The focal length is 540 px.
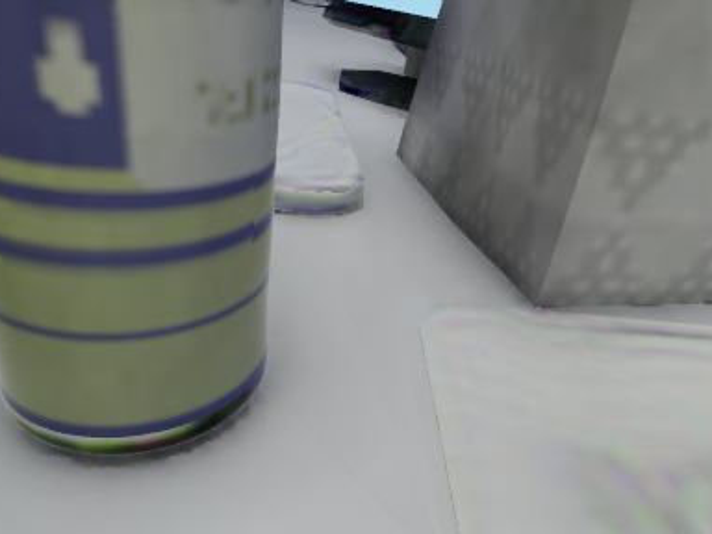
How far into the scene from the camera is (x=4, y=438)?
107mm

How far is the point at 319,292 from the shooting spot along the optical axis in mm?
166

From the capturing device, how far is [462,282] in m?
0.182

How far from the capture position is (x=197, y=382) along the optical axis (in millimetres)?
100

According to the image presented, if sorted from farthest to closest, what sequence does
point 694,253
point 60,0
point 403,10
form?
point 403,10
point 694,253
point 60,0

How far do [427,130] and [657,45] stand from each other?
0.131 meters

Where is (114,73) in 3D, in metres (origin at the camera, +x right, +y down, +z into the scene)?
(-0.030, -0.024, 0.070)

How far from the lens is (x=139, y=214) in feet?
0.263

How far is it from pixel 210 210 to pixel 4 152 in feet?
0.087

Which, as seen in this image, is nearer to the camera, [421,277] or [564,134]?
[564,134]

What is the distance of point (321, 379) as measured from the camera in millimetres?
131

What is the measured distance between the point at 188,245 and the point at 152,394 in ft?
0.094

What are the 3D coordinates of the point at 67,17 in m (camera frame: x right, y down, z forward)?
(-0.034, -0.029, 0.067)

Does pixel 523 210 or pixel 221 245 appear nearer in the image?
pixel 221 245

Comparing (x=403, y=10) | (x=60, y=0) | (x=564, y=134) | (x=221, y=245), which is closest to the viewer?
(x=60, y=0)

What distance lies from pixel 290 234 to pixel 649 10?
0.428 ft

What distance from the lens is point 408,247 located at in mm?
201

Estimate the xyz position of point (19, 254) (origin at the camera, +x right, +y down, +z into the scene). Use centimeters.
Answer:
(-4.8, -0.2, 8.2)

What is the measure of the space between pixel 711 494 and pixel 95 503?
0.121 meters

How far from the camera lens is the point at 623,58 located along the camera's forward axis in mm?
133

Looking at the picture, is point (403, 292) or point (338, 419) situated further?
point (403, 292)

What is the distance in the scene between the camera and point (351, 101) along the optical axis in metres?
0.420

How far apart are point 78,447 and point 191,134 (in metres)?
0.061
